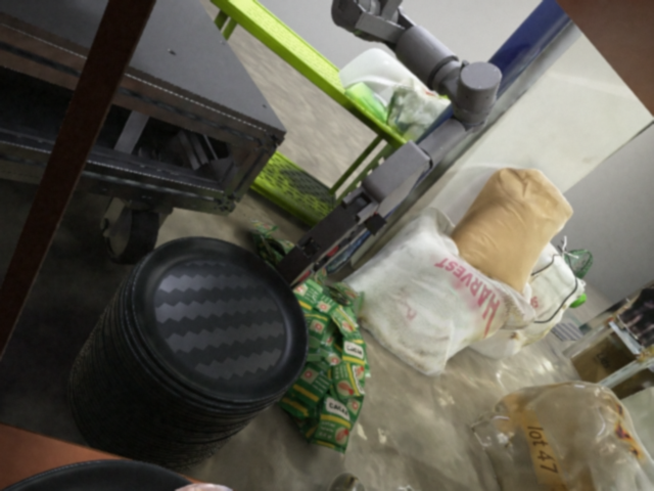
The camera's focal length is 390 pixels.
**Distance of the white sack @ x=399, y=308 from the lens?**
About 41.8 inches

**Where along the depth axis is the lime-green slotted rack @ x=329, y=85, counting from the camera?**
About 39.9 inches

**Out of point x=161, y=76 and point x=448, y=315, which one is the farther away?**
Point x=448, y=315

